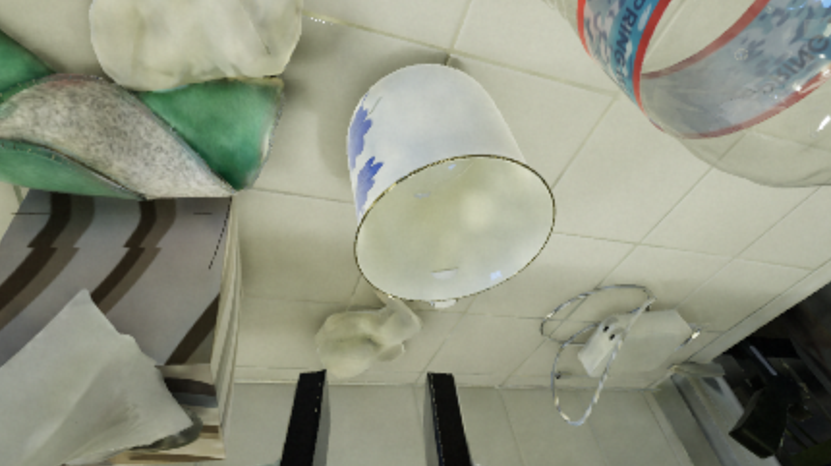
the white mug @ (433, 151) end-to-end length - 11.6 cm
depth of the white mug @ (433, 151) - 18.6 cm
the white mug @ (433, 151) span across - 8.1 cm
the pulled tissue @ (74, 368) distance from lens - 16.7 cm
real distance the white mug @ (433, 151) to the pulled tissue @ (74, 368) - 15.3 cm
